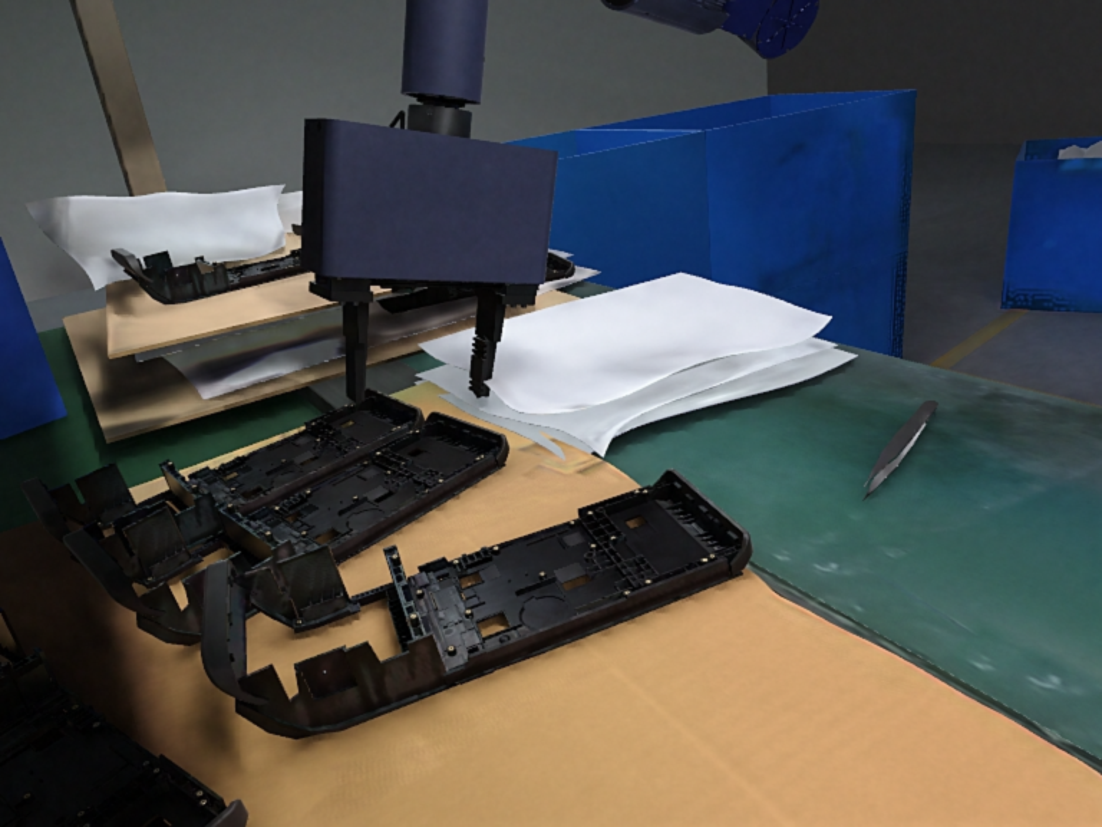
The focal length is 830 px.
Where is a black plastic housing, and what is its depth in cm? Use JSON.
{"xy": [336, 506], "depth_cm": 46.2}
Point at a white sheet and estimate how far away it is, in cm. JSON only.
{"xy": [530, 371], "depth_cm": 56.0}
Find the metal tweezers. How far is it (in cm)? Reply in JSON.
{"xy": [886, 463], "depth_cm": 42.9}
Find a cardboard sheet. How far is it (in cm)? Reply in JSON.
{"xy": [157, 395], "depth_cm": 67.7}
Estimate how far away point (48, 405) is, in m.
0.70
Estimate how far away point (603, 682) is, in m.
0.31
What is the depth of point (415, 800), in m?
0.28
